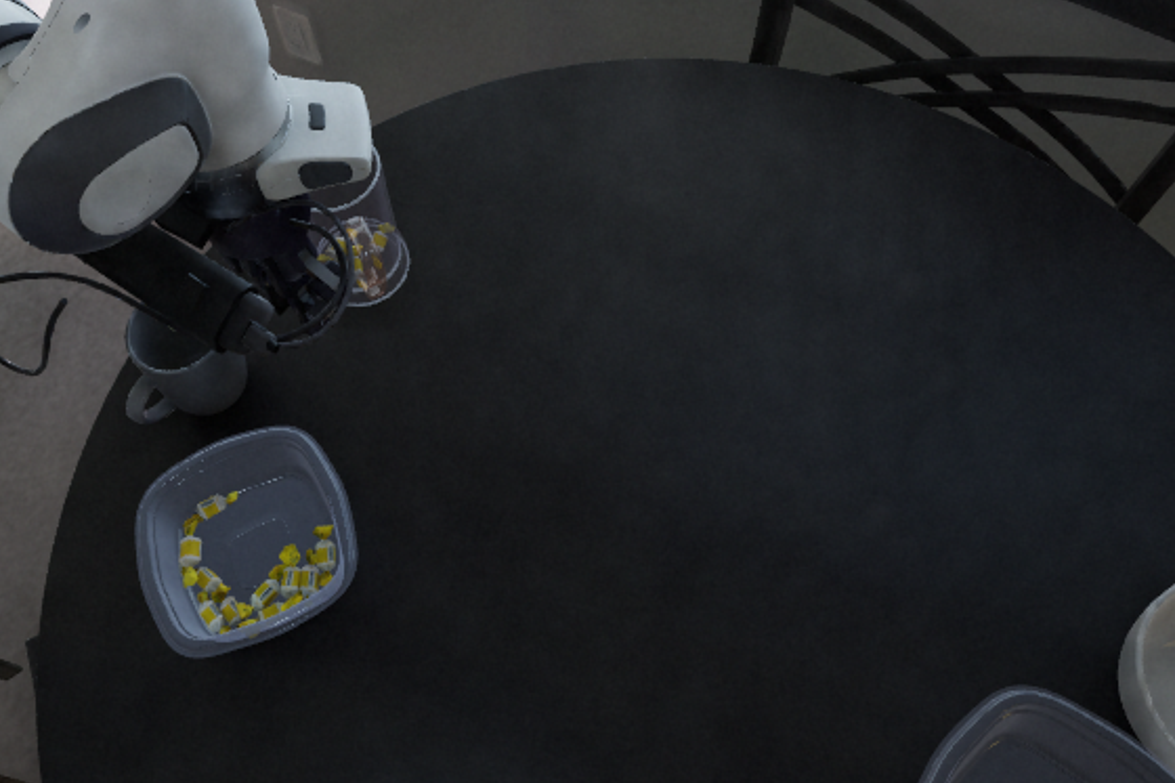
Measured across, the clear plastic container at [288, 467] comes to 178 millimeters.
